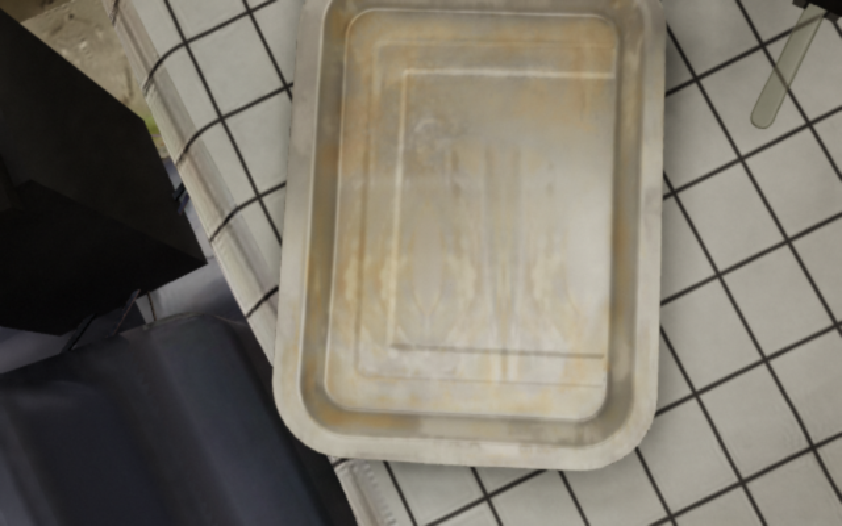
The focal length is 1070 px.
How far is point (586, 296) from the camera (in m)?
0.530
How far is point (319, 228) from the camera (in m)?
0.538
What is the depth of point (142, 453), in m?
0.685
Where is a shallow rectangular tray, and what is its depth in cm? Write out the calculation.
Location: (501, 238)
Edges: (283, 227), (661, 236)
Apparent size = √((661 − 283)² + (236 − 227)²) = 378 px
True size ≈ 18.7 cm
Distance = focal length × true size / apparent size = 1070 × 18.7 / 378 = 52.9 cm
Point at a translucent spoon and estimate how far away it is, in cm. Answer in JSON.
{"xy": [775, 100], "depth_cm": 48.5}
